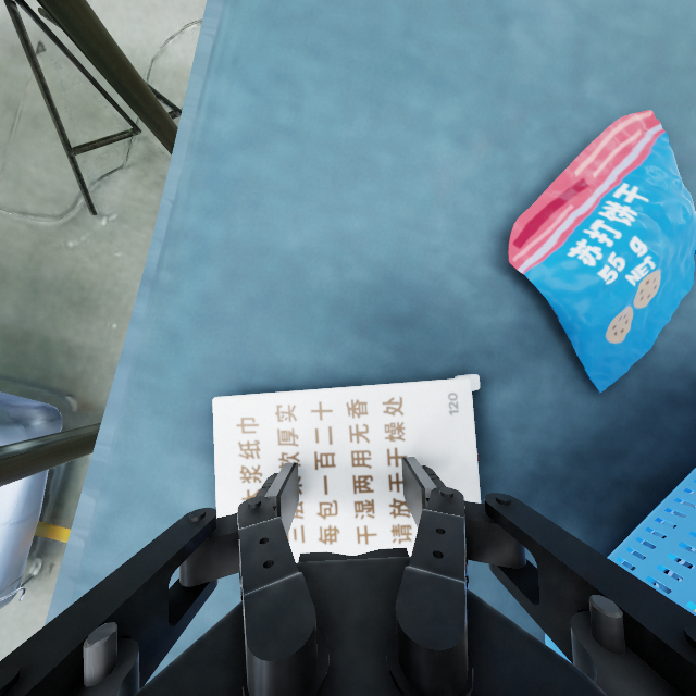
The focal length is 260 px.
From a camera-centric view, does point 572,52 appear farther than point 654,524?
Yes

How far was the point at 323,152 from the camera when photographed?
162mm

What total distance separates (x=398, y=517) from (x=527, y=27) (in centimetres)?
31.5

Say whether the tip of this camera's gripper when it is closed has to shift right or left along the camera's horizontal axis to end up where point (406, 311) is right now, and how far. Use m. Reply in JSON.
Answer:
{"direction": "right", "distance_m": 0.034}

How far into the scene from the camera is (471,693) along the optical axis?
0.04 metres

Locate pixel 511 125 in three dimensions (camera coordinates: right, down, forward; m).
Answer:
(0.105, -0.142, 0.164)

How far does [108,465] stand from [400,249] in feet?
0.72

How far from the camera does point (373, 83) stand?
0.16 metres

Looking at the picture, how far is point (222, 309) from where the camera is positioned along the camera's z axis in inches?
6.17

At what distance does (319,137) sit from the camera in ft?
0.53

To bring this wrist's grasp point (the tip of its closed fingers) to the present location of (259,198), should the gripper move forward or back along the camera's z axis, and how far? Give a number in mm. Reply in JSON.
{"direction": "forward", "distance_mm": 20}

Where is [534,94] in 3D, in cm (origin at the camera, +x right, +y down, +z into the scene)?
(12.0, -16.3, 16.5)

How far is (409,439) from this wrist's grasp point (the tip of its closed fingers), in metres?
0.04

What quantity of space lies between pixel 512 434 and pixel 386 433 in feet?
0.26

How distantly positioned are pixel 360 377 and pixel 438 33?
0.23m

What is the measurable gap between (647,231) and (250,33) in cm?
26.3

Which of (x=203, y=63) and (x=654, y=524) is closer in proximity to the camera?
(x=654, y=524)

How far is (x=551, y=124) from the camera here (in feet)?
0.54

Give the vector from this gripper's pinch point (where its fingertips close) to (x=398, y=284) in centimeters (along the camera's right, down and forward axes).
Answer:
(3.0, -11.1, 1.9)

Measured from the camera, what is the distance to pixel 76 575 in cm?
14.9

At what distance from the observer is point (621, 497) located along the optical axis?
15.5 cm

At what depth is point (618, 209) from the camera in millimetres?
139

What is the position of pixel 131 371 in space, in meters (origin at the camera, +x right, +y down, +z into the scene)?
(-0.130, 0.014, 0.154)

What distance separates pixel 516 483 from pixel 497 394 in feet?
0.18
